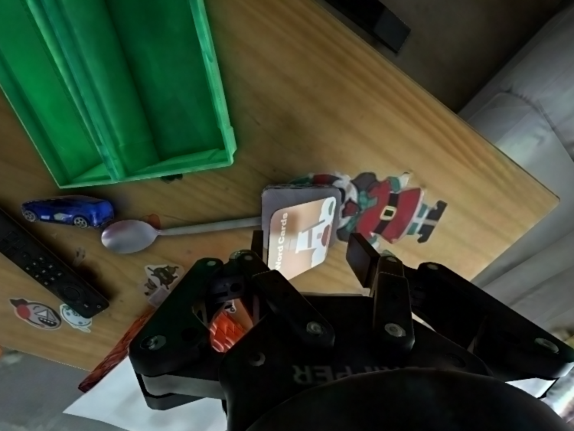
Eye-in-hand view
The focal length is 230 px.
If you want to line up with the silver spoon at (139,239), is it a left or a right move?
Pretty sure it's left.
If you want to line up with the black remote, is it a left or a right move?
Pretty sure it's left.
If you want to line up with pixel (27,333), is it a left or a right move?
Pretty sure it's left.
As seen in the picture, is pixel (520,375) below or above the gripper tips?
Pixel (520,375) appears below the gripper tips in the picture.
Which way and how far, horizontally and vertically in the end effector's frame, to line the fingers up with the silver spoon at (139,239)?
It's 162 mm to the left and 28 mm down in the gripper's frame.
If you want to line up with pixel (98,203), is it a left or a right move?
Pretty sure it's left.
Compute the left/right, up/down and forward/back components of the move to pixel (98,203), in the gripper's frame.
The TCP reaches pixel (98,203) after a tool-frame translation of 181 mm to the left, 15 mm up and 50 mm forward.
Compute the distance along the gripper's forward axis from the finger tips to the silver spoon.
65 mm in the pointing direction.
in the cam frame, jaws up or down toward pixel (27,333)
Down, as the camera sees it.
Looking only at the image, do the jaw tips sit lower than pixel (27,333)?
No.
